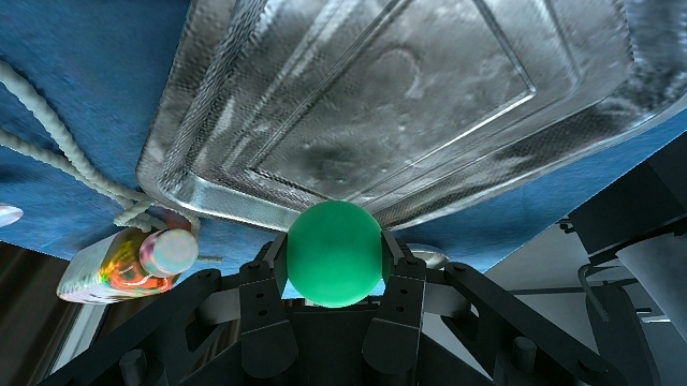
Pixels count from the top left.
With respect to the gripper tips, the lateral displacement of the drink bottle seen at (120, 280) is 18 cm left.
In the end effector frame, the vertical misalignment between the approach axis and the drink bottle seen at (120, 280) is 5 cm down.
